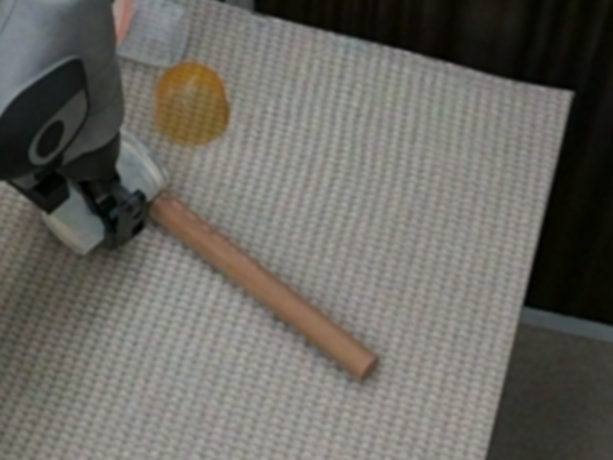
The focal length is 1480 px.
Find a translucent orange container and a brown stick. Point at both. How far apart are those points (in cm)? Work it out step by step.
Translucent orange container: pixel (195, 115), depth: about 142.6 cm
Brown stick: pixel (281, 293), depth: about 135.8 cm
Gap in the image plane: about 19.8 cm
Depth gap = 142.6 - 135.8 = 6.8 cm
Distance = sqrt(gap in the image plane^2 + depth gap^2) = sqrt(19.8^2 + 6.8^2) = 20.9 cm
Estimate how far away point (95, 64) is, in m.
1.153
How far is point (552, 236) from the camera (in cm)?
200.9
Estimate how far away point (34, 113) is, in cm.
109.3
